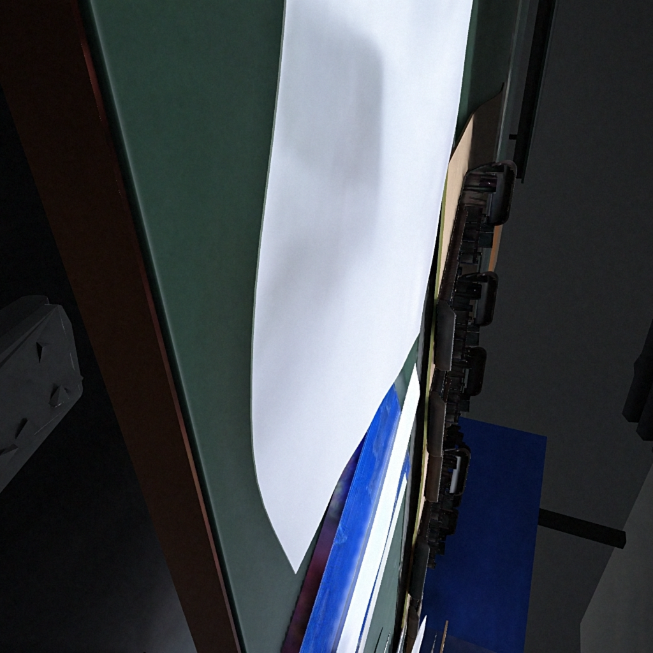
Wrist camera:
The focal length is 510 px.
- distance the black plastic housing at [468, 227] and the white sheet at [322, 344]
Report lengths in inches. No need to be exact.
- 15in
- Depth reading at the white strip at [371, 565]? Report lengths in inches. No need to be exact.
- 12in
- I need the actual distance from the spot at [294, 242] to the white strip at [371, 565], not the on-screen one. Report lengths in inches. No need to be exact.
- 10in
- So which is further, the black plastic housing at [468, 227] or the spot at [90, 217]?
- the black plastic housing at [468, 227]
- Which object lies further away from the lens, the white sheet at [322, 344] or the spot at [606, 538]?
- the spot at [606, 538]
